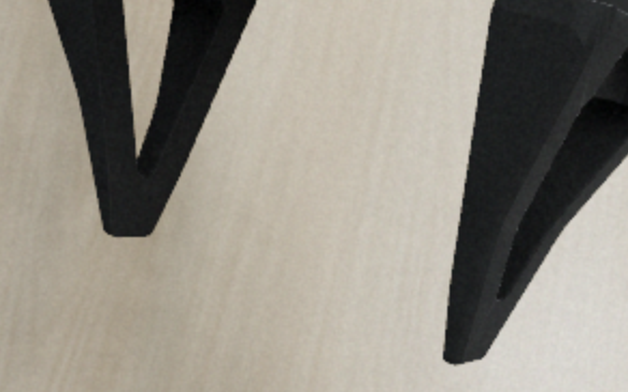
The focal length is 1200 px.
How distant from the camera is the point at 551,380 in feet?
1.755

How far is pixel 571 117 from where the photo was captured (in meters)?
0.212

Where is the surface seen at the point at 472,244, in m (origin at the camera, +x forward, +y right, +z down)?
(0.226, 0.030, 0.009)

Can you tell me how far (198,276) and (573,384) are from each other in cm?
17.6

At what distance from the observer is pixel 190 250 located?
1.807 ft

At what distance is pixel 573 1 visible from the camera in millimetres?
199

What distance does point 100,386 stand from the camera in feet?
1.737

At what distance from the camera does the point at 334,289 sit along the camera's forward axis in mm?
547

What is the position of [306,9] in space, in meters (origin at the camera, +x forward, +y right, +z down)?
(0.593, -0.003, -0.091)

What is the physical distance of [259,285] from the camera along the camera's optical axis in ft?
1.792

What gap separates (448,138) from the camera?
573 millimetres

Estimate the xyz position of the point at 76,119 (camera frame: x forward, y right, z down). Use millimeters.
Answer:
(570, -109, -35)

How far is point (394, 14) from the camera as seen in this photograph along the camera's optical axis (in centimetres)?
59.4
